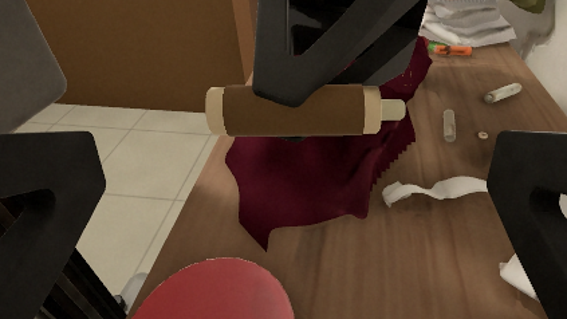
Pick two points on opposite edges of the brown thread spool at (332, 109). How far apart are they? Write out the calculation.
Physical size ≈ 5.9 cm
Edges: (205, 111), (404, 109)
Apparent size = sqrt((404 - 205)^2 + (111 - 109)^2) = 199 px
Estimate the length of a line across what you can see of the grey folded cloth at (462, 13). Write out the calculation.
Physical size ≈ 11.8 cm
Edges: (435, 13), (501, 13)
Apparent size = 501 - 435 = 66 px
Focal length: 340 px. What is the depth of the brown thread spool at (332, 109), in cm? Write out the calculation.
Depth = focal length * physical size / apparent size = 340 * 5.9 / 199 = 10.1 cm
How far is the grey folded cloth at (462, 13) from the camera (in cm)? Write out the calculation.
Depth = focal length * physical size / apparent size = 340 * 11.8 / 66 = 60.8 cm
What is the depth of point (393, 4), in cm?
10.9
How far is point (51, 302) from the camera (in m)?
0.52
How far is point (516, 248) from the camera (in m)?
0.07
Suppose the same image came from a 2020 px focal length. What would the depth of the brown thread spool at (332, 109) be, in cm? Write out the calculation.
Depth = focal length * physical size / apparent size = 2020 * 5.9 / 199 = 59.9 cm
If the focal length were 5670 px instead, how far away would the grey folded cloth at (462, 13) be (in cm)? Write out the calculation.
Depth = focal length * physical size / apparent size = 5670 * 11.8 / 66 = 1013.7 cm
